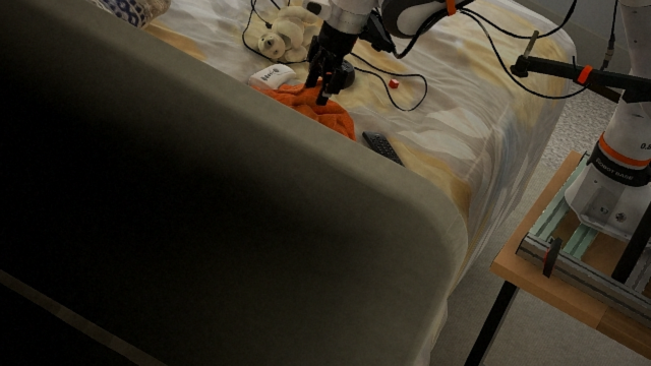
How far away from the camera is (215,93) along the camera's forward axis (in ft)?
10.887

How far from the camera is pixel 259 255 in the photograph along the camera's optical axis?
3.484m

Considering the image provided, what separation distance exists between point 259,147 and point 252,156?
0.025 metres

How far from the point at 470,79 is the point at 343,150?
5.828ft

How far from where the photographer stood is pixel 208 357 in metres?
3.699

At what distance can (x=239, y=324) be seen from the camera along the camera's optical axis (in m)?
3.613

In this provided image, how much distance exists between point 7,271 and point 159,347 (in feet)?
1.009

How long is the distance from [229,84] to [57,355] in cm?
76.1

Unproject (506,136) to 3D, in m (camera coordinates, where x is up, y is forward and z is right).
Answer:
(0.108, 4.972, 0.420)

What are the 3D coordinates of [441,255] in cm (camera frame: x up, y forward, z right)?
(-11.2, 330.0, 18.0)

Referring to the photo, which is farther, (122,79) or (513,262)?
(513,262)

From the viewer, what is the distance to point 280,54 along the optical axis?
15.675ft

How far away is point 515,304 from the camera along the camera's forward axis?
18.328 feet

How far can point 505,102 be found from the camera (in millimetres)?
5059

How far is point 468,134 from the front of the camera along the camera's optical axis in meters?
4.820

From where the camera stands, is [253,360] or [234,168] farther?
[253,360]

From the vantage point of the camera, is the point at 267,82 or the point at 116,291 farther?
the point at 267,82
